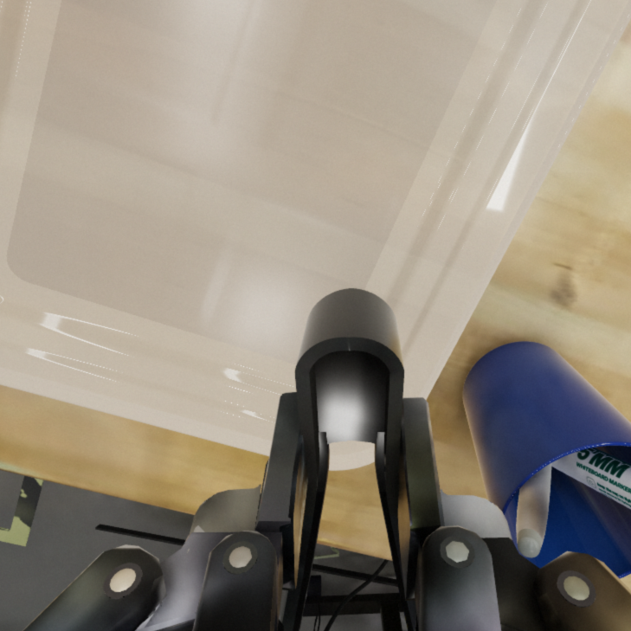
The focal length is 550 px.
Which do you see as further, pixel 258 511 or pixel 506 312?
pixel 506 312

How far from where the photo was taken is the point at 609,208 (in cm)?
26.4

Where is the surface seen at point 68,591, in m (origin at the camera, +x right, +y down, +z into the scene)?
(-0.038, 0.042, 0.095)

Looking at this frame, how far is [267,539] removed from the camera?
10.2 centimetres

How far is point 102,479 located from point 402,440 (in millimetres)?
271

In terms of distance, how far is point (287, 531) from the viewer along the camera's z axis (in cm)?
10.8

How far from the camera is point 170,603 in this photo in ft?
0.32

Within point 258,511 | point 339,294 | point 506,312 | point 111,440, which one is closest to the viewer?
point 258,511

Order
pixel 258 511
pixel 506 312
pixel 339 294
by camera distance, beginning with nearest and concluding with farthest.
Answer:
pixel 258 511 → pixel 339 294 → pixel 506 312

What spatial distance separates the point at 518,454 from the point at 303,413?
147 mm

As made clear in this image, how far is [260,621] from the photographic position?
9.0 cm

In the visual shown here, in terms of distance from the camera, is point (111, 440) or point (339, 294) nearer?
point (339, 294)

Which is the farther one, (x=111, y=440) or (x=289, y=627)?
(x=111, y=440)

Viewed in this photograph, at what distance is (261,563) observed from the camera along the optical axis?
0.10 m

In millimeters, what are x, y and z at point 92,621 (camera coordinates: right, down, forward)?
(-32, 45, 91)

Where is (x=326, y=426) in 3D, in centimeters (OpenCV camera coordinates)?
(0.4, 2.5, 13.3)

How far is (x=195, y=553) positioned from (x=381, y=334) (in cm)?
5.3

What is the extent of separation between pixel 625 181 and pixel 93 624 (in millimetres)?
278

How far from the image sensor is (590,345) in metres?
0.30

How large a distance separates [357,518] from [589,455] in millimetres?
159

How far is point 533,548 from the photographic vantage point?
0.628 ft

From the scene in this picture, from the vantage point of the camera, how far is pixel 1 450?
33.3cm

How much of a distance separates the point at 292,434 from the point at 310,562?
0.146ft
